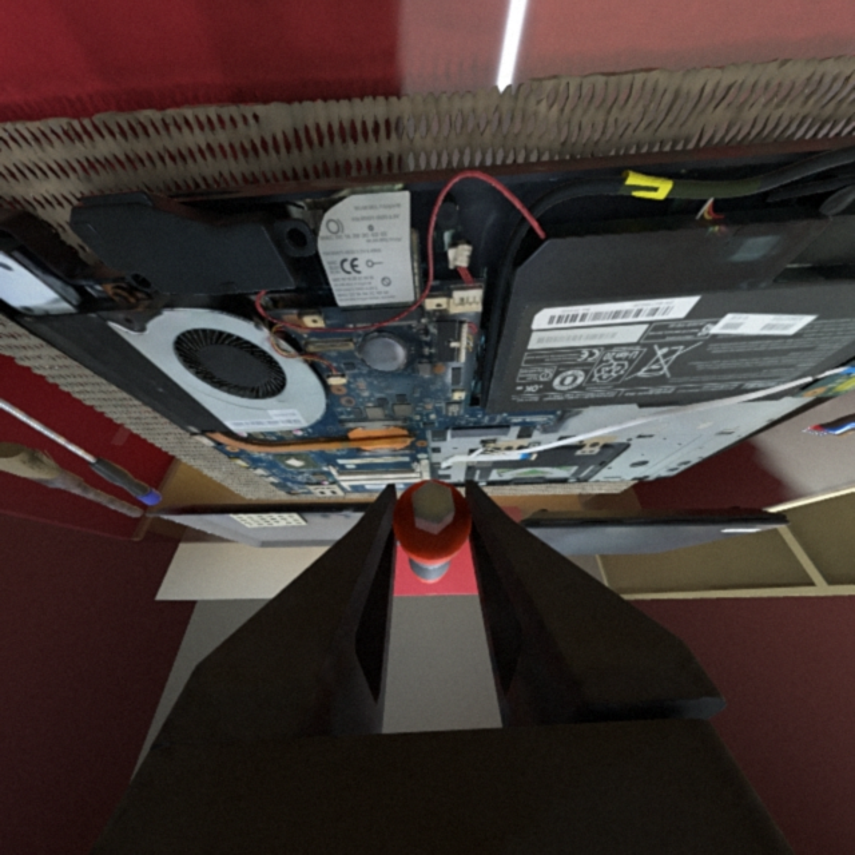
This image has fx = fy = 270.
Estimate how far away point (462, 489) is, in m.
0.30
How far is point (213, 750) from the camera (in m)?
0.03
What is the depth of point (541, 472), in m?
0.26
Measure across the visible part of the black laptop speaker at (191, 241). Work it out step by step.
Actual size ~ 2.8 cm
Opposite edges: (182, 293), (197, 208)
Size in the image = sqrt((197 - 182)**2 + (293 - 208)**2) = 86 px
